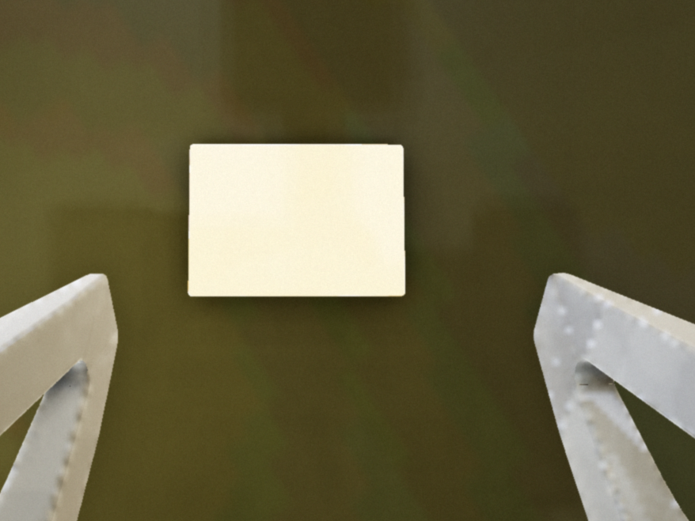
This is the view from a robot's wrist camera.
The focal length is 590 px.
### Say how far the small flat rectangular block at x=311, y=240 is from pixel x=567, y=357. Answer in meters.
0.058

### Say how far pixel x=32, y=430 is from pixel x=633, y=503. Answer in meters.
0.083

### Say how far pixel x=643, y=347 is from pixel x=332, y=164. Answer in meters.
0.075

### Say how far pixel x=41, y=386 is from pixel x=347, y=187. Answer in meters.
0.078

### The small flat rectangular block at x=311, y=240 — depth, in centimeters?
13.0

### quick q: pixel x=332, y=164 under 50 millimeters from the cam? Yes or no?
no

